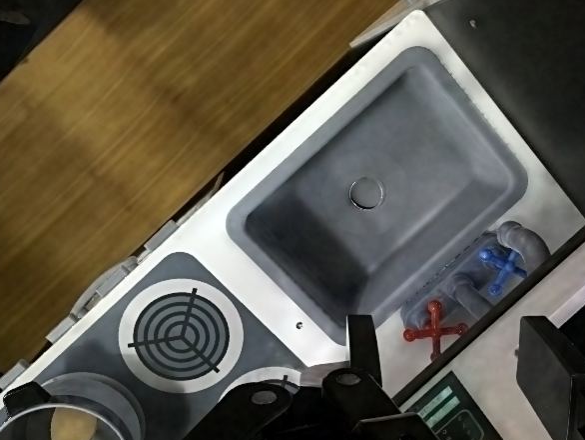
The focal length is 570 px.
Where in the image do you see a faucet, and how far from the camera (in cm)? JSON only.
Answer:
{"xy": [532, 242], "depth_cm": 41.1}

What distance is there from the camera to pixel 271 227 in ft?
2.02

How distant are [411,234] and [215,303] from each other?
0.744 ft

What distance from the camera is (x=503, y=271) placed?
1.666ft

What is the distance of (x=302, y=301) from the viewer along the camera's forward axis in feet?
1.83

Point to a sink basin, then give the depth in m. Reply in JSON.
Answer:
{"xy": [336, 255], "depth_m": 0.626}

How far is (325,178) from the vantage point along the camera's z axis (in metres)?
0.61

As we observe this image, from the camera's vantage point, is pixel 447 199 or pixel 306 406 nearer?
pixel 306 406

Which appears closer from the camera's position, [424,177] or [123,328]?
[123,328]

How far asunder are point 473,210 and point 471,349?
0.820 feet

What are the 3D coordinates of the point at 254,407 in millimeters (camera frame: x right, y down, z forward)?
(-7, 37, 112)

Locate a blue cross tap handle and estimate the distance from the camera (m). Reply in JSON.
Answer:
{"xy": [497, 261], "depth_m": 0.504}

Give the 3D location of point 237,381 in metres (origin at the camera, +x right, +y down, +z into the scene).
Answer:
(-0.055, 0.160, 0.573)

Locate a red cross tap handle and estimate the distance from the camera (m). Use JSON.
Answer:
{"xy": [434, 307], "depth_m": 0.507}

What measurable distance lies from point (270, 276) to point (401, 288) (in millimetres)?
132

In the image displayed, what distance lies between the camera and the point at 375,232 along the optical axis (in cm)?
62.4

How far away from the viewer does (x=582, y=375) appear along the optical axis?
126mm

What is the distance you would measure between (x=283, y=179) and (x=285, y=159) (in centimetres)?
1.9

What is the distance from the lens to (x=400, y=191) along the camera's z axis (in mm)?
616

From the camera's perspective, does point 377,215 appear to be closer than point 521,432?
No

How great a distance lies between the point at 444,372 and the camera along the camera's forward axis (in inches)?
13.90
